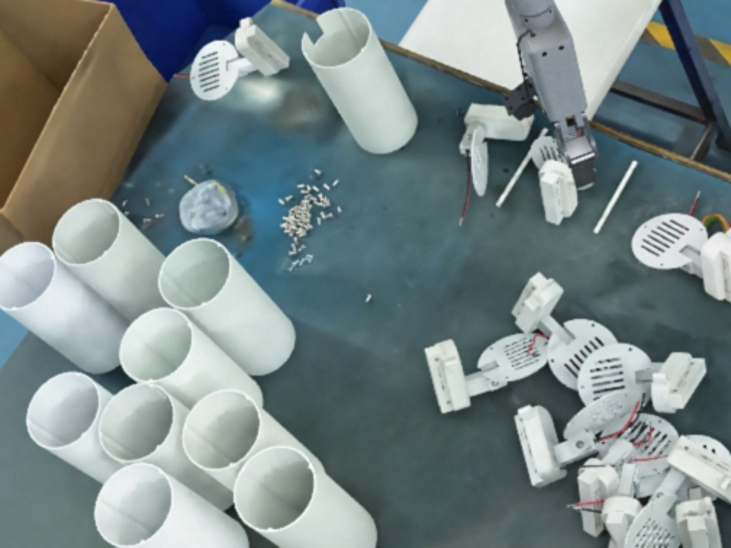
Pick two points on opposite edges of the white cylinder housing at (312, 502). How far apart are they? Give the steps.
Real size ≈ 8.4 cm
Edge pixels: (275, 544), (333, 479)
Size in pixels = √((333 - 275)² + (544 - 479)²) = 87 px
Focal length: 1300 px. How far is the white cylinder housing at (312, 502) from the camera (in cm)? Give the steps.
Distance from the camera = focal length · real size / size in pixels = 1300 · 8.4 / 87 = 125.5 cm
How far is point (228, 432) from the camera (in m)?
1.380
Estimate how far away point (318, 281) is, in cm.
157.2
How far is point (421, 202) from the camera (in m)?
1.587
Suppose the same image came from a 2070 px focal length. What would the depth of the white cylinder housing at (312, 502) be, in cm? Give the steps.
Distance from the camera = focal length · real size / size in pixels = 2070 · 8.4 / 87 = 199.9 cm
